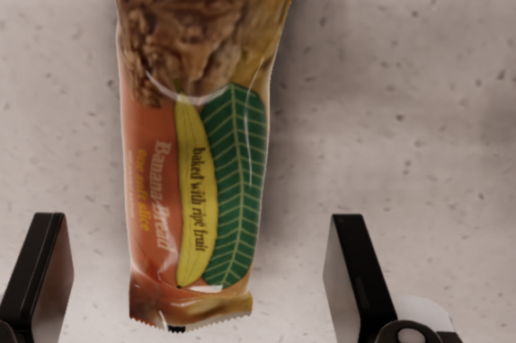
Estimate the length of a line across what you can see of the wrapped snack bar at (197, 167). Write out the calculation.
Actual size ≈ 4.0 cm
Edge pixels: (124, 167), (266, 167)
Size in the image = 266 - 124 = 142 px
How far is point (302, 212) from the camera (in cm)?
21.5
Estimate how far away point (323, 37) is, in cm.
18.0
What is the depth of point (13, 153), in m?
0.202
